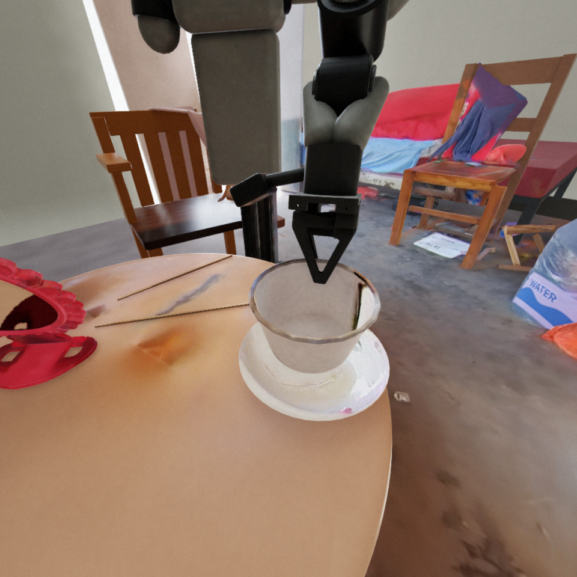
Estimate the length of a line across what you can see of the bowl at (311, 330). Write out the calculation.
True size ≈ 12.5 cm
Edge pixels: (262, 272), (355, 344)
Apparent size = √((355 - 262)² + (344 - 272)²) = 118 px
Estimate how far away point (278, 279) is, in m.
0.319
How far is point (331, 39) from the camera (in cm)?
25.6
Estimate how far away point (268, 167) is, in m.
0.627
